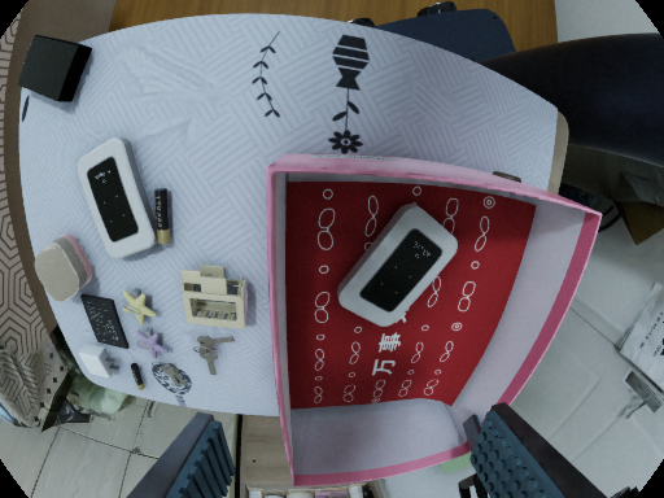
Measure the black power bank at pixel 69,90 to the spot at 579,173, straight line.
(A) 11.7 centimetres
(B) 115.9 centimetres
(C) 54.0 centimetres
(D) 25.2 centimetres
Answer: (B)
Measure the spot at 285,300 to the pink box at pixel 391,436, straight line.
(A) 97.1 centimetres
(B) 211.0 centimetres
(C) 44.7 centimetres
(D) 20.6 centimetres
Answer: (D)
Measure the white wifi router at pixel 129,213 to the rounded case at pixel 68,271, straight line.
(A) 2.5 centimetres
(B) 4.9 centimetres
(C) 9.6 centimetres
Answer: (C)
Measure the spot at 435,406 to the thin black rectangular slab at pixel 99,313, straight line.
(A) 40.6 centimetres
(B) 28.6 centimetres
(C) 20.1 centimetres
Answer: (A)
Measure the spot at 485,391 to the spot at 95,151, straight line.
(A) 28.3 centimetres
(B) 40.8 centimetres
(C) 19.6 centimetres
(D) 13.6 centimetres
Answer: (B)
